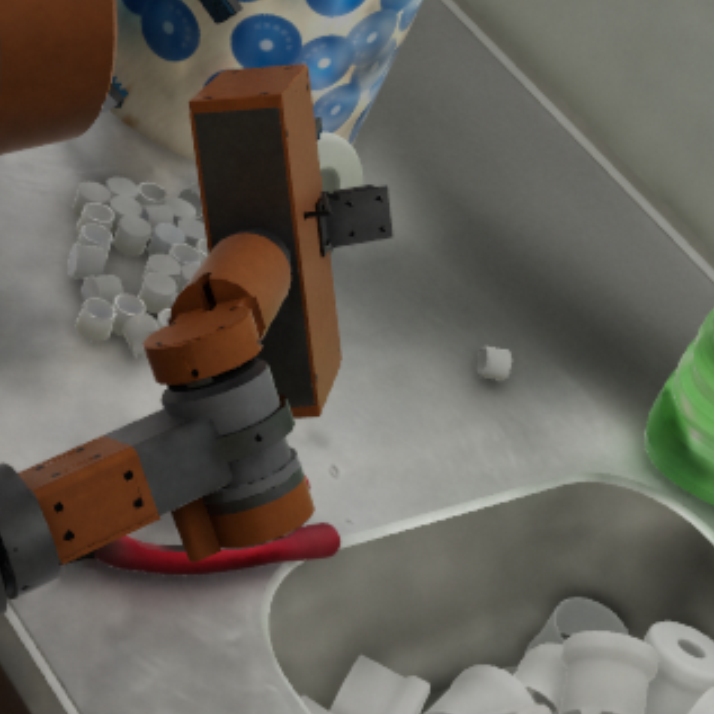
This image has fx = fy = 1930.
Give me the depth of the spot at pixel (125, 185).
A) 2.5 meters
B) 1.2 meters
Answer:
B
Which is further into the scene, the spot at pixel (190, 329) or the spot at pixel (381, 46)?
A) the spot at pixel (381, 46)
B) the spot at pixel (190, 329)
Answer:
A
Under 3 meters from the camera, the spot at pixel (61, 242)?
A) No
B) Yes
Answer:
B
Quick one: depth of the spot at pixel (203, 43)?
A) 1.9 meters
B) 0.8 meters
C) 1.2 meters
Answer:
C
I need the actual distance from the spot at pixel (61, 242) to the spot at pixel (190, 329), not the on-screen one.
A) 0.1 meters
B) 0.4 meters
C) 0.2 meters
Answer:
B
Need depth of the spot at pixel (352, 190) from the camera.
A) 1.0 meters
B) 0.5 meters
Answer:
A
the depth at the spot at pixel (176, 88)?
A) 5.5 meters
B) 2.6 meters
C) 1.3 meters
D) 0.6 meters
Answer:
C
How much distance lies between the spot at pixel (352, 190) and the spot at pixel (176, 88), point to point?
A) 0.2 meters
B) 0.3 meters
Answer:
B
